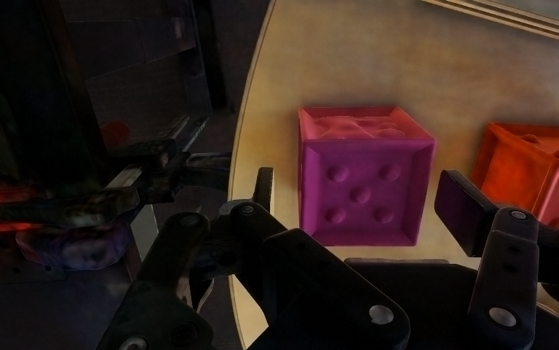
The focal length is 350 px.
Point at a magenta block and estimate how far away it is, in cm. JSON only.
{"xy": [369, 201], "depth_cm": 16.1}
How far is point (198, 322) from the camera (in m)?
0.076
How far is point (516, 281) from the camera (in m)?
0.082
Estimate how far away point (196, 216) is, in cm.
11.5
